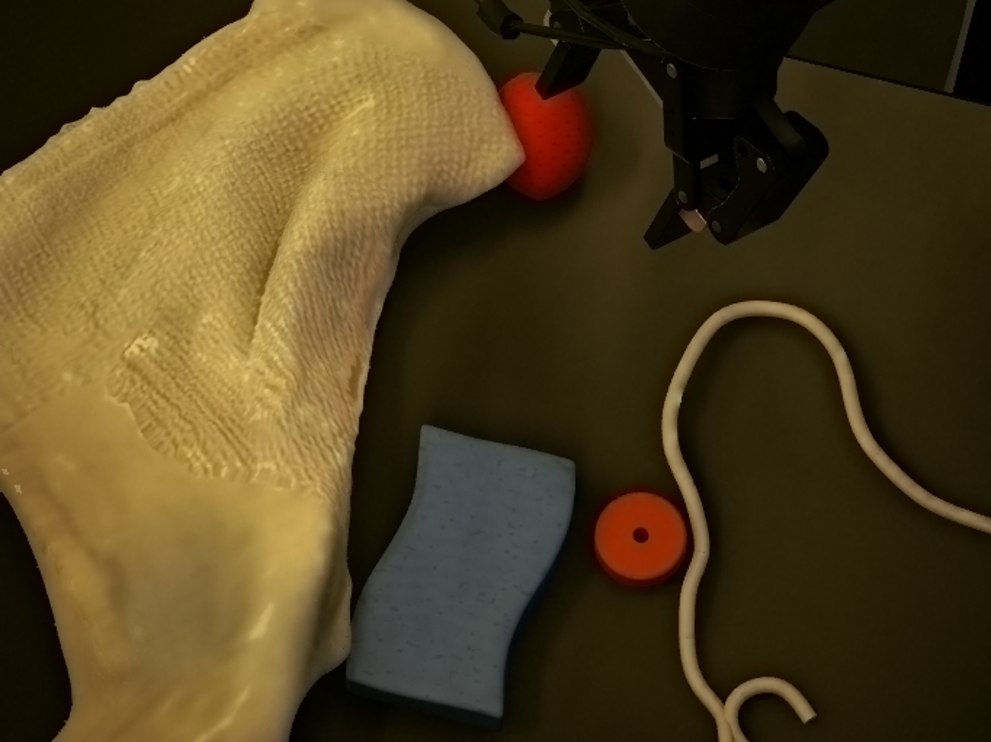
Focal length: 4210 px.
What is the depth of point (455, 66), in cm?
171.1
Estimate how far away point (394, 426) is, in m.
1.702
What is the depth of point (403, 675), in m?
1.637
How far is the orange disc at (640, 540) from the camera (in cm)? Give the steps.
True size ≈ 3.8 cm
Edges: (640, 492), (640, 586)
Size in pixels = 586 − 492 = 94 px
Depth = focal length × true size ÷ size in pixels = 4210 × 3.8 ÷ 94 = 170.2 cm
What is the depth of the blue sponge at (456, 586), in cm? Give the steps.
True size ≈ 11.3 cm
Edges: (414, 709), (506, 444)
Size in pixels = √((506 − 414)² + (709 − 444)²) = 281 px
Depth = focal length × true size ÷ size in pixels = 4210 × 11.3 ÷ 281 = 169.3 cm
